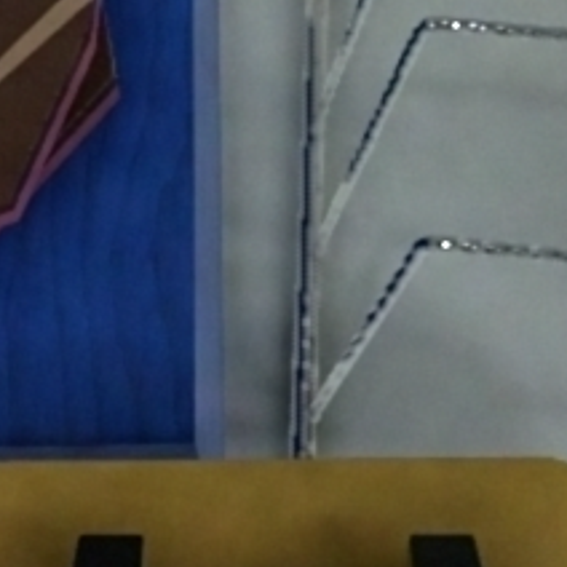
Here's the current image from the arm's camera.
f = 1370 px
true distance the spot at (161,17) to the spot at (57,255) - 3.9 centimetres.
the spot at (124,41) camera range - 19.9 centimetres.
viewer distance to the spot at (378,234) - 31.4 centimetres.
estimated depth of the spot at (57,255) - 18.8 centimetres.
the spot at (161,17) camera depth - 20.0 centimetres.
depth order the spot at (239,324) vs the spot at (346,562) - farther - The spot at (239,324).
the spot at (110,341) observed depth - 18.4 centimetres.
